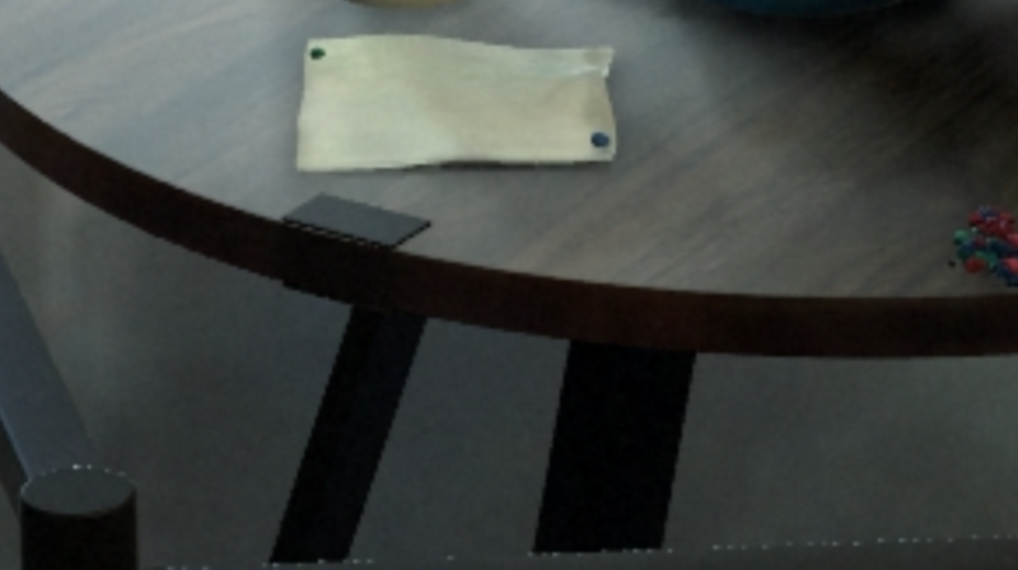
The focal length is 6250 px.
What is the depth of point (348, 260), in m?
2.320
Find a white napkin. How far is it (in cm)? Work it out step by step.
Location: (512, 99)
Endpoints: (301, 104), (608, 94)
Span in pixels = sqrt((608 - 301)^2 + (104 - 94)^2) = 307 px
True span: about 12.1 cm
Depth = focal length * true span / span in pixels = 6250 * 12.1 / 307 = 246.3 cm
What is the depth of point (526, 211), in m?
2.343
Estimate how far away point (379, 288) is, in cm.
231.6
